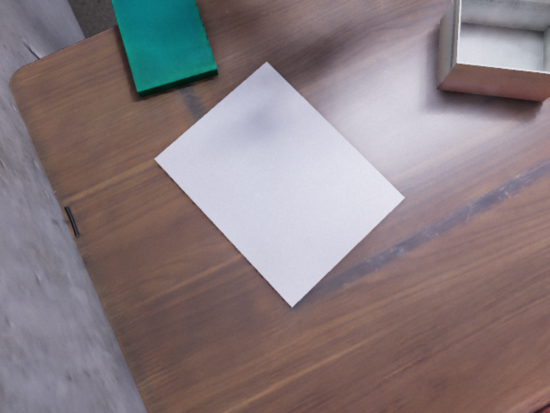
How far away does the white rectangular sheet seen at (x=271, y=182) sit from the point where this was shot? 646 mm
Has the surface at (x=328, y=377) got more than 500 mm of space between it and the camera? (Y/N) Y
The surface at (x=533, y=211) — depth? 643 mm
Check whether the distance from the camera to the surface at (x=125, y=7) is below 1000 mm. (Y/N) Y
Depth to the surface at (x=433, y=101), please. 673 mm
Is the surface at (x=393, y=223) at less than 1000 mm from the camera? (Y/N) Y
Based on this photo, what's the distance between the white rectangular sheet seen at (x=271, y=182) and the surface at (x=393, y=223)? 177 mm
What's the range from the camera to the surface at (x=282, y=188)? 645 mm
